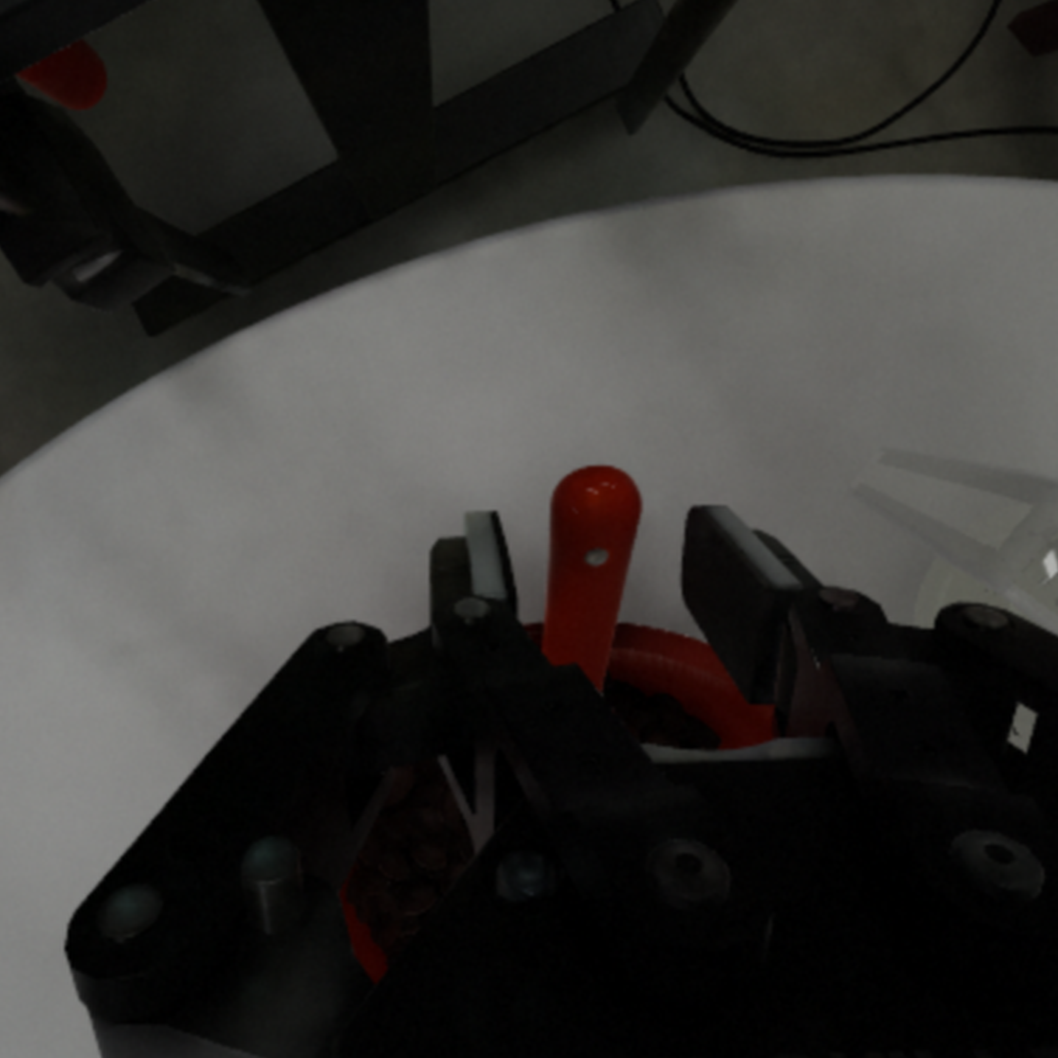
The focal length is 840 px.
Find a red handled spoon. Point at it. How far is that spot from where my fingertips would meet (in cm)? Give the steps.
Where the fingertips would meet: pixel (590, 550), depth ≈ 17.0 cm
Red handled spoon: pixel (579, 610), depth ≈ 17.5 cm
Ahead = object depth - fingertip depth = 17.5 - 17.0 = 0.5 cm
Right of the fingertips ≈ -0.1 cm
Down from the fingertips ≈ 1.3 cm
Straight-line distance = √(ahead² + right² + down²) = √(0.5² + (-0.1)² + 1.3²) = 1.4 cm
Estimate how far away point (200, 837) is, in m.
0.086
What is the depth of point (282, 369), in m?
0.243
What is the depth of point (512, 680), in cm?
9.9
